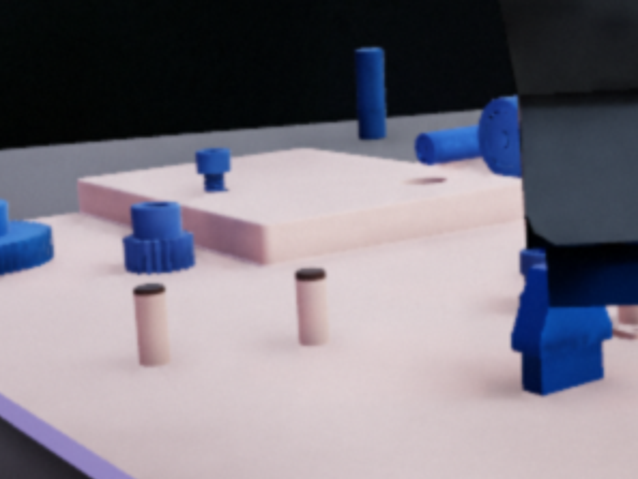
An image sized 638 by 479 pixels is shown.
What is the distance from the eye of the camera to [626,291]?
0.189 meters

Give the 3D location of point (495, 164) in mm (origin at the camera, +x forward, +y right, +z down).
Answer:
(601, 72, -31)

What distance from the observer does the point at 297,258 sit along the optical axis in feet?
1.494

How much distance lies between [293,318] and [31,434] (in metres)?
0.090

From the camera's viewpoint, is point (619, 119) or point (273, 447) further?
point (273, 447)

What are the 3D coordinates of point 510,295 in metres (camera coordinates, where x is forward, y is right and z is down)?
(0.396, 0.051, 0.015)

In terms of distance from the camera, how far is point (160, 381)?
13.09 inches

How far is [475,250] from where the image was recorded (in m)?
0.459

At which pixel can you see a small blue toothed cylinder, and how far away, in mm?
(160,230), 451 mm

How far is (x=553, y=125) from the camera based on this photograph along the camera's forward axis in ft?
0.560

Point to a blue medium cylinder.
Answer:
(374, 89)

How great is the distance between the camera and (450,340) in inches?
13.92

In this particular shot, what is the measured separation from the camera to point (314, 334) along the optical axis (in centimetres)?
35.5

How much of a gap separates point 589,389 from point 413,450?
1.98 inches

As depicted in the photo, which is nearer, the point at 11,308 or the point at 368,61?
the point at 11,308

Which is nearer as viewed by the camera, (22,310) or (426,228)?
(22,310)

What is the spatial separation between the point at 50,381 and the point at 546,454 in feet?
0.407

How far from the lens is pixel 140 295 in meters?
0.342

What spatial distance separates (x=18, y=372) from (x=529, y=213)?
0.201m
